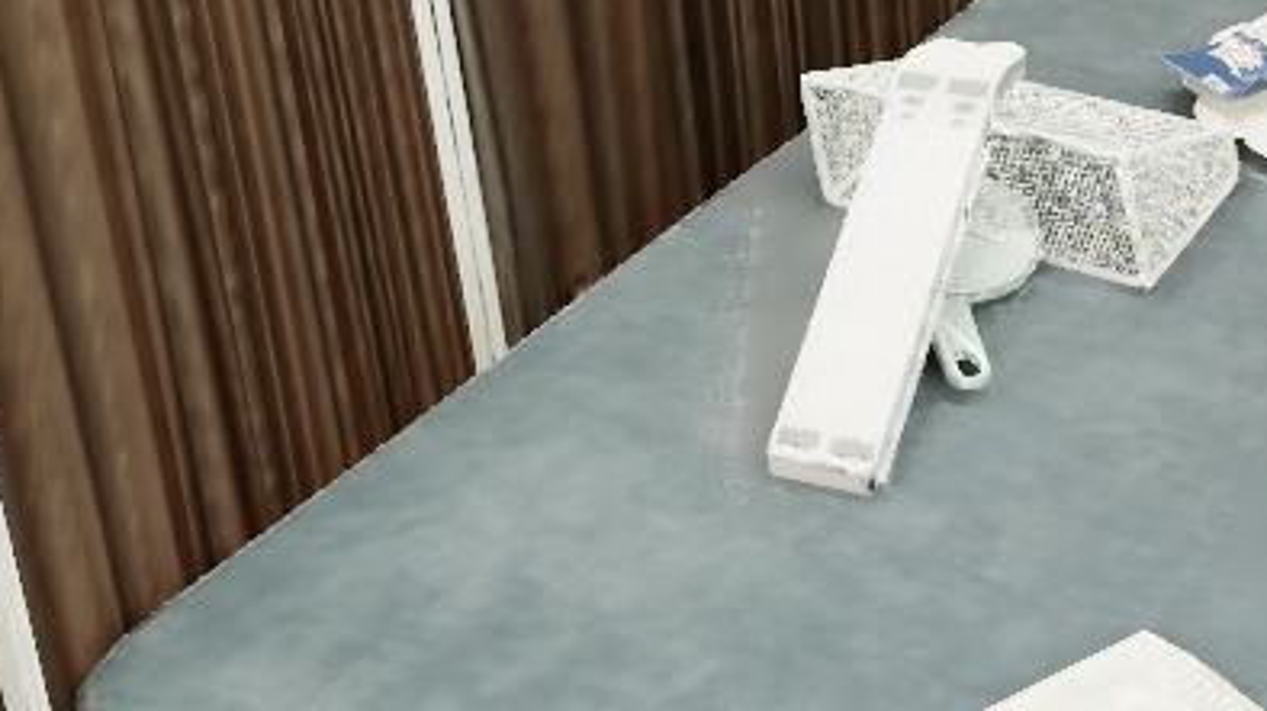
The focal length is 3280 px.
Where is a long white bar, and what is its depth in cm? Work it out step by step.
Position in the image: (895, 313)
Opposite edges: (839, 241), (951, 279)
Size in the image = √((951 − 839)² + (279 − 241)²) = 118 px
Real size ≈ 6.0 cm
Distance = focal length × real size / size in the image = 3280 × 6.0 / 118 = 166.8 cm
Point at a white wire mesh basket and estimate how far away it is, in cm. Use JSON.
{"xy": [1091, 133], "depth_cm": 168.6}
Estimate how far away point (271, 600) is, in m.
1.513
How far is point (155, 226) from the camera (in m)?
1.485
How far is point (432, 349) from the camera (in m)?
1.760
